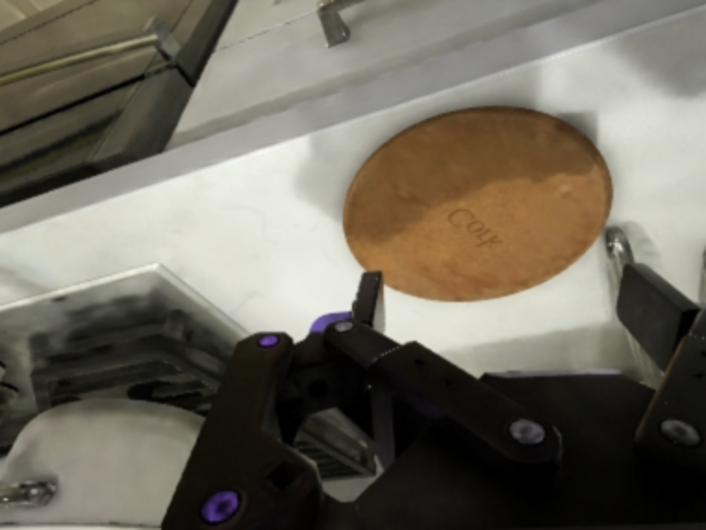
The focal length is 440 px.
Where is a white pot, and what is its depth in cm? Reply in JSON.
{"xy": [58, 479], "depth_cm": 36.1}
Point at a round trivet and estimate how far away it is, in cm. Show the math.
Location: (464, 238)
Endpoints: (345, 203), (611, 203)
Span in the image = 611 - 345 = 266 px
Actual span ≈ 17.7 cm
Distance = focal length · actual span / span in the image = 440 · 17.7 / 266 = 29.3 cm
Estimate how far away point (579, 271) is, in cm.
36.6
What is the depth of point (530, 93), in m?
0.24
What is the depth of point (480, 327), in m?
0.43
